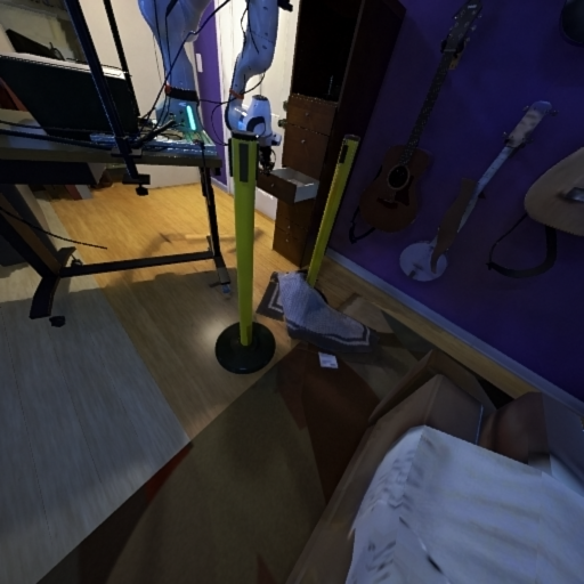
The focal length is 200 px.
For my depth test, please say which of the banjo seen at (427,261) and the barrier post seen at (254,343) is the farther object. The banjo
For my depth test, please say which of the acoustic guitar seen at (389,204) and the big guitar seen at (562,211) is the farther object. The acoustic guitar
For my depth test, please say which of the surface at (204,208) and the surface at (484,387) is the farther object. The surface at (204,208)
For my depth test, please say which of the surface at (233,368) and the mat seen at (292,288) is the farther object. The mat seen at (292,288)
Can you tell how far the surface at (257,327) is from the camera? ~1.26 metres
What's the depth to the surface at (368,341)? ~1.29 metres
Does the surface at (359,147) sit beyond the 0.8 metres mark from the camera? Reply YES or NO. YES
2 metres — is the surface at (165,341) closer than that to the camera? Reply YES or NO. YES
